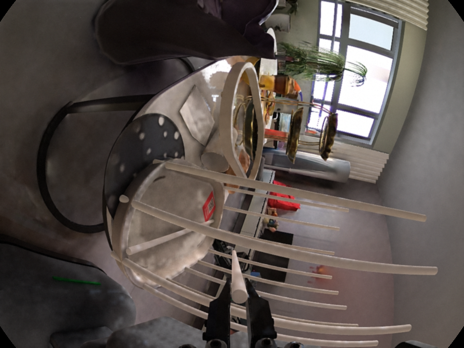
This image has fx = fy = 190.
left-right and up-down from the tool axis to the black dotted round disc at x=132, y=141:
Left by 14cm, then up by 11cm.
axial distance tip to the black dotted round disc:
12cm.
